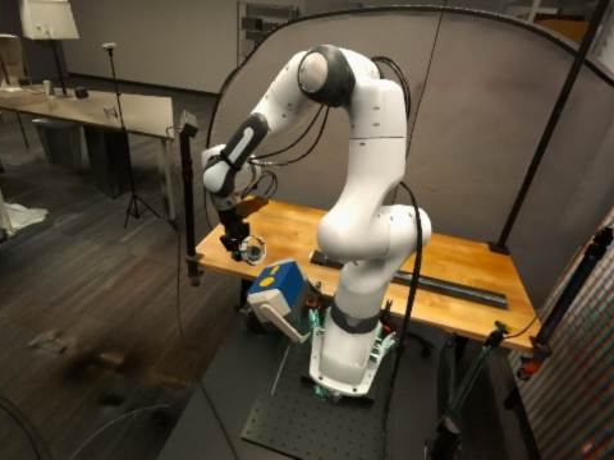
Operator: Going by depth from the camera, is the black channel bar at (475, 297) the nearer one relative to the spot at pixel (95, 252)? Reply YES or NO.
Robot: YES
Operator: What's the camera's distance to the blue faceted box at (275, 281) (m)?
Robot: Roughly 0.82 meters from the viewpoint.
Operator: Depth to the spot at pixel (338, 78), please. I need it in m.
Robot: The spot at pixel (338, 78) sits about 0.64 meters away.
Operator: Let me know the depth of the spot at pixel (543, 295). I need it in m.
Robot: About 1.72 meters from the camera.
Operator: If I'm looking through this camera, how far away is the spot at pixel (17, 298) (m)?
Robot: About 1.95 meters.
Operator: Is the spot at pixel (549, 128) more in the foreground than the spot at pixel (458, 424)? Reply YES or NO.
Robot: NO
